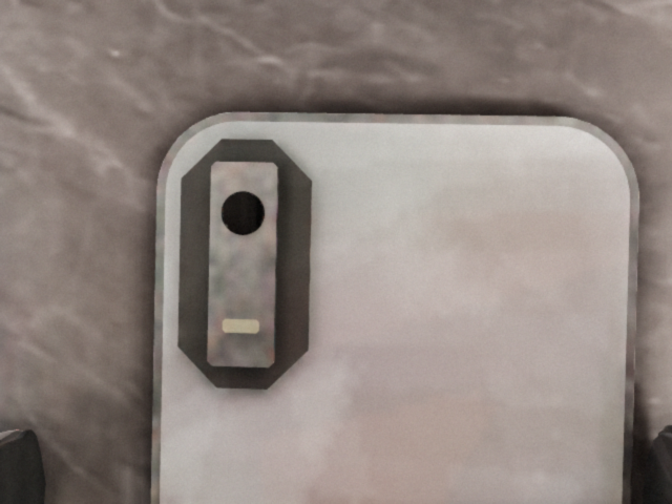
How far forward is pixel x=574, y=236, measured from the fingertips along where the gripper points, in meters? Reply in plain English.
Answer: The gripper's remaining advance to be level with pixel x=574, y=236 is 0.012 m.
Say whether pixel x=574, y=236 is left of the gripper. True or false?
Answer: false
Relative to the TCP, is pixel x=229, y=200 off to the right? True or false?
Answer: false
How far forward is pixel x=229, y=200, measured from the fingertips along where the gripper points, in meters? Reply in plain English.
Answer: Along where the gripper points, the separation between its tips and pixel x=229, y=200 is 0.013 m.
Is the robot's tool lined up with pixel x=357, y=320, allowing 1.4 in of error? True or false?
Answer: true
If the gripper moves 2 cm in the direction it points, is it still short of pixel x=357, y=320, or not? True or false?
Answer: false
